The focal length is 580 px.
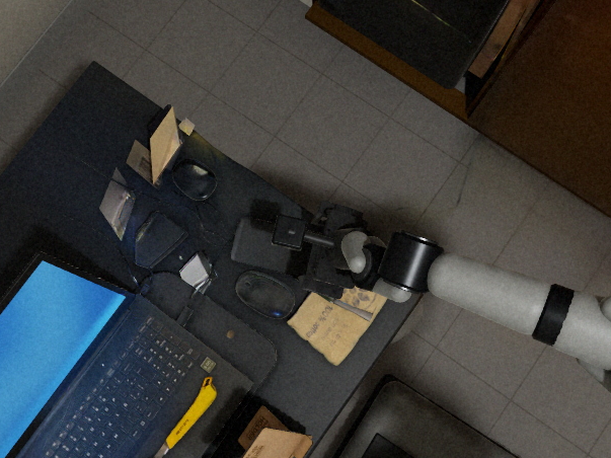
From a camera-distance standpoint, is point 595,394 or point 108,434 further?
point 595,394

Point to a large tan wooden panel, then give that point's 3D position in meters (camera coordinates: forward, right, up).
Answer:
[274,452], at (0.777, -0.042, -0.300)

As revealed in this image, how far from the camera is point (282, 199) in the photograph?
98.4cm

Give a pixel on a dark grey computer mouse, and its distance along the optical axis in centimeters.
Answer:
[271, 302], 92.3 centimeters

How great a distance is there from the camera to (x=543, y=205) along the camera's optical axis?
177.2cm

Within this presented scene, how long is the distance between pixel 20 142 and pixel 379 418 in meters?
1.360

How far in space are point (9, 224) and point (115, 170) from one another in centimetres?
20.0

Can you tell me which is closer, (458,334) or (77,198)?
(77,198)

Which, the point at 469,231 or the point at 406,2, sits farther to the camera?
the point at 469,231

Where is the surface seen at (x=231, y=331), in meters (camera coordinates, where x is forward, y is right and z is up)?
(0.924, -0.118, -0.164)

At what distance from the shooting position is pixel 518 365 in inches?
66.55

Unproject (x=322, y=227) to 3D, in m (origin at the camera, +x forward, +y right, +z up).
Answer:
(0.976, 0.028, 0.002)

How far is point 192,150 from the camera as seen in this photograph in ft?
3.279

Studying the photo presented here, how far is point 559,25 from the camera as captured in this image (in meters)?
1.203

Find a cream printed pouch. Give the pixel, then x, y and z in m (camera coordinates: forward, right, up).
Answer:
[342,328], at (0.930, 0.060, -0.159)

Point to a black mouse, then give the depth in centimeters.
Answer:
(189, 181), 96.2 centimeters

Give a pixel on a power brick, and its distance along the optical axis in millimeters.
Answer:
(170, 236), 948 millimeters

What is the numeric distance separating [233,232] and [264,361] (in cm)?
21.8

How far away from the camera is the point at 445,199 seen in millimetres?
1776

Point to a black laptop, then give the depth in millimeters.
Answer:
[82,442], 885 millimeters

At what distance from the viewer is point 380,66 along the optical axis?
184.1cm

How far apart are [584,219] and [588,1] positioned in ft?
2.714

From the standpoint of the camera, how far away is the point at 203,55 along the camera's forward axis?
6.101 feet
